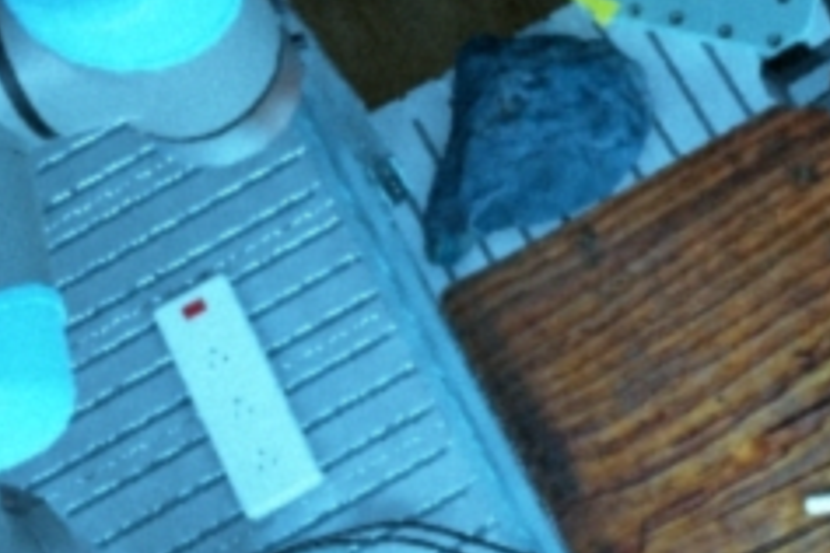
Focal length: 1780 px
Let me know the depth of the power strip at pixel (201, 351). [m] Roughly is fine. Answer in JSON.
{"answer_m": 1.6}
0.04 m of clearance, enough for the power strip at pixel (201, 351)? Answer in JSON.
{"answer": false}
